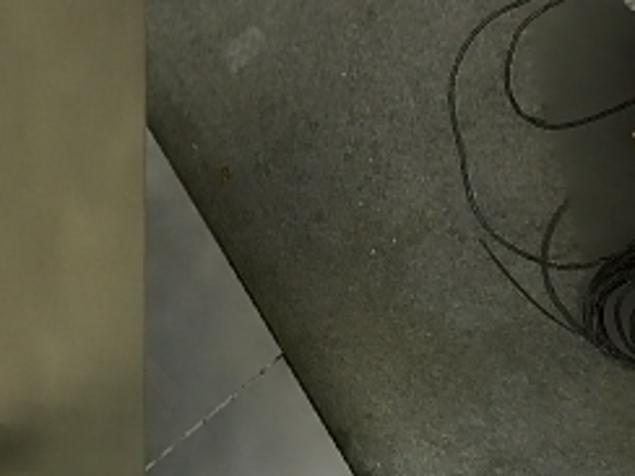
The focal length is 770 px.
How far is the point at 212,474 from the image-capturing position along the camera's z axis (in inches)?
32.46

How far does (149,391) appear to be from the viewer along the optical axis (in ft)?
2.627

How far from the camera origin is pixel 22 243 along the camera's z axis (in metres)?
0.132

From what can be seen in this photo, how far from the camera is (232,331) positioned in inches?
41.47

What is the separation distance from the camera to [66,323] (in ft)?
0.486

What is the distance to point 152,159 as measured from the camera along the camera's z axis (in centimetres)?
112.1

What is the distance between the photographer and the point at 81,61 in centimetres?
15.0

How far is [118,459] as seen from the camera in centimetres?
17.5

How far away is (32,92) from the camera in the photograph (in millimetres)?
133
